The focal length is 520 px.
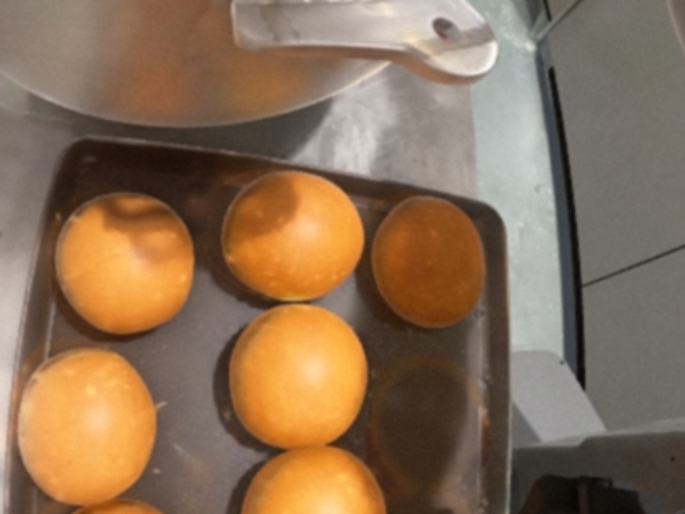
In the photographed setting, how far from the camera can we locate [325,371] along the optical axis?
319 mm

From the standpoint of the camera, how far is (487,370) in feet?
1.393

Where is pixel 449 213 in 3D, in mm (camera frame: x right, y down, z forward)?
(82, -34, 395)

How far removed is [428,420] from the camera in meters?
0.398

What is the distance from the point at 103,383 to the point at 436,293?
0.771 ft

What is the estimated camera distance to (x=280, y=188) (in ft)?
1.162

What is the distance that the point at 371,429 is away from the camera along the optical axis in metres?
0.381

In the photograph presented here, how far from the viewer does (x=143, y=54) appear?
211mm

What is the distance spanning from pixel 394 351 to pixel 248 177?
0.182 m

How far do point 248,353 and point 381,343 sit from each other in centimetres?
12.3

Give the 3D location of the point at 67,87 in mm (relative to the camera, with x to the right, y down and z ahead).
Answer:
(-142, -93, 239)

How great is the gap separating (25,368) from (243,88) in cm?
23.5

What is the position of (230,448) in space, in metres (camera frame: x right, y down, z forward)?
(-0.080, 0.134, 0.346)

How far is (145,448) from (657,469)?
0.432 metres

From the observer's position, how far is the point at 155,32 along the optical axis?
7.84 inches

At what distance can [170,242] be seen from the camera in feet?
1.067

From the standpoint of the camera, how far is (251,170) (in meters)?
0.408

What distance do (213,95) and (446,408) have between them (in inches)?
11.66
